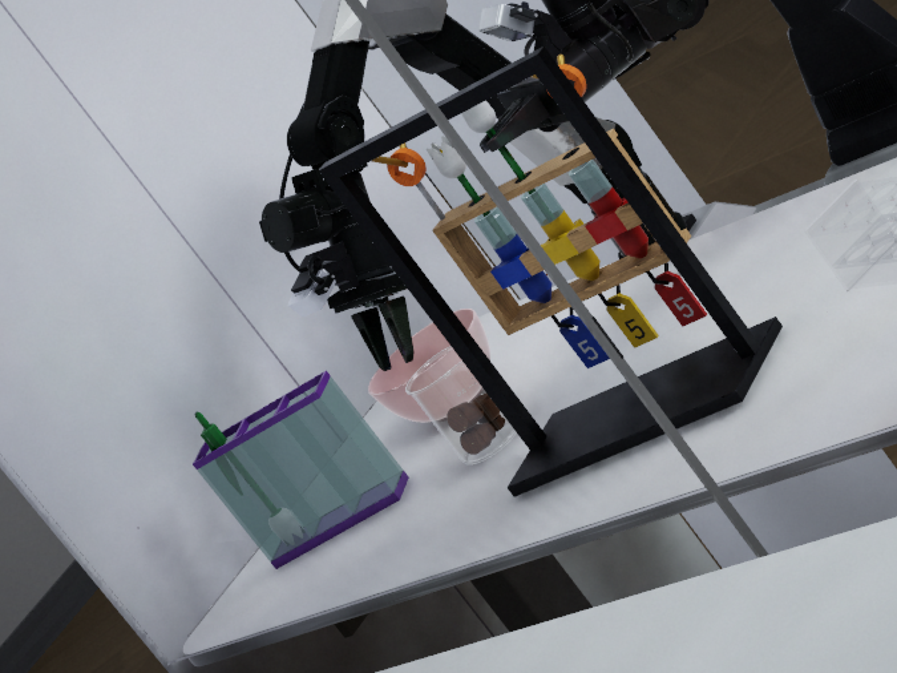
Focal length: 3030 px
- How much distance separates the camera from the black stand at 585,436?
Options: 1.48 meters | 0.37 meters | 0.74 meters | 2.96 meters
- 2.96 meters
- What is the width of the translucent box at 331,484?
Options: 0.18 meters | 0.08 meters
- 0.18 meters
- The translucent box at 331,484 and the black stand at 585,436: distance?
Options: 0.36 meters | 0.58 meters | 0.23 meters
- 0.36 meters
